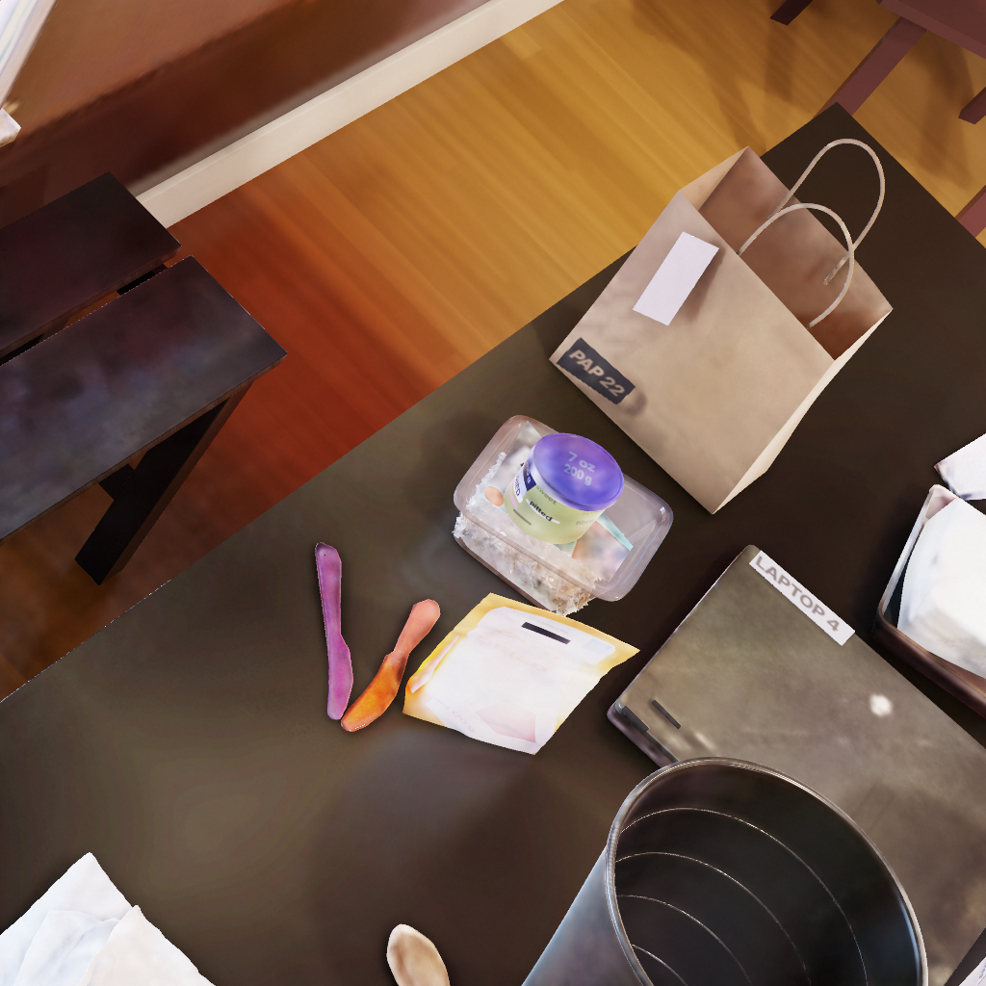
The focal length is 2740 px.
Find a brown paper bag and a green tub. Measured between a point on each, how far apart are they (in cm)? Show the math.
Brown paper bag: pixel (712, 348), depth ~ 255.8 cm
Green tub: pixel (582, 469), depth ~ 244.0 cm
Difference in the image plane ~ 17.0 cm
Depth difference = 255.8 - 244.0 = 11.8 cm
Straight-line distance = sqrt(difference in the image plane**2 + depth difference**2) = sqrt(17.0**2 + 11.8**2) = 20.7 cm
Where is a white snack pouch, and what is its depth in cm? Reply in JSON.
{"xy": [474, 689], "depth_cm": 232.3}
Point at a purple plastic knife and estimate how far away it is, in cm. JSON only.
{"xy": [335, 653], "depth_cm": 234.5}
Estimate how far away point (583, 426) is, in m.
2.666
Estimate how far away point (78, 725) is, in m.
2.181
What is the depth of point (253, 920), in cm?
215.6
